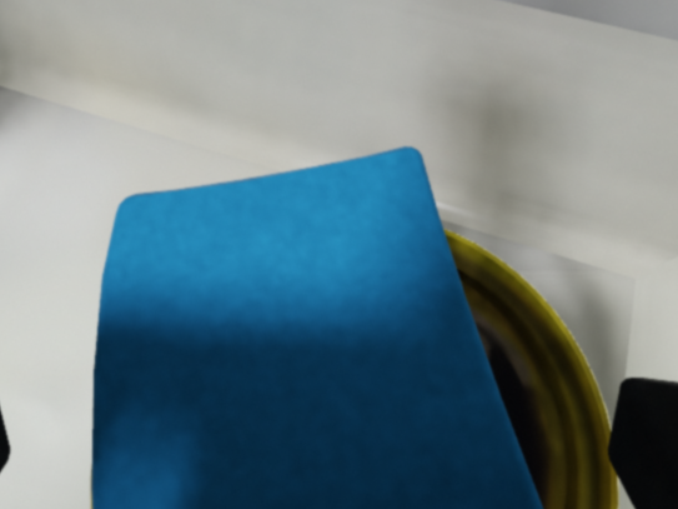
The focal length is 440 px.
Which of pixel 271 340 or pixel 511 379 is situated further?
pixel 511 379

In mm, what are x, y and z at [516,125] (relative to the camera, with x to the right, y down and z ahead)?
(72, -51, 181)

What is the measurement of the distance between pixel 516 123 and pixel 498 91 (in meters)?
0.015

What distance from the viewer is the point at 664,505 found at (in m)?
0.054

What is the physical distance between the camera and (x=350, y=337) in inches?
3.19

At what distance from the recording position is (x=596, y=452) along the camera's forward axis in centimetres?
9.2

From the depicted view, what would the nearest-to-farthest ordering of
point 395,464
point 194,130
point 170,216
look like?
point 395,464, point 170,216, point 194,130

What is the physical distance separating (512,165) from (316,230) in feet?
0.443

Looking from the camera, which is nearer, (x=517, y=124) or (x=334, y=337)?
(x=334, y=337)

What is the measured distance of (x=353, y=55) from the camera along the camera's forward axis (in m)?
0.185

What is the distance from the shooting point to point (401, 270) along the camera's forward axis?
8.8 cm

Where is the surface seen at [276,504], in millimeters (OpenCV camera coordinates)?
(-10, 41, 68)

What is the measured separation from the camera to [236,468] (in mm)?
70

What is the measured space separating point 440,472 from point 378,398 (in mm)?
16

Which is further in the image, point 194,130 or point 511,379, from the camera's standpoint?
point 194,130

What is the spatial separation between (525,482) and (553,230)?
0.166m

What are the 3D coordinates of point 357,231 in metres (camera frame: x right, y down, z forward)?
(0.004, -0.004, 0.092)

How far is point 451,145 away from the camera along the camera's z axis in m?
0.199

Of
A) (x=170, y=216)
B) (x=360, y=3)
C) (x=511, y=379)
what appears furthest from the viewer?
(x=360, y=3)

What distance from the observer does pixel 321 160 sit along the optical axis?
0.231m

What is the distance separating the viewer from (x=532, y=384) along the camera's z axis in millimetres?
114

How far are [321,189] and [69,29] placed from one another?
208mm

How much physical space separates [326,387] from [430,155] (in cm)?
15.4
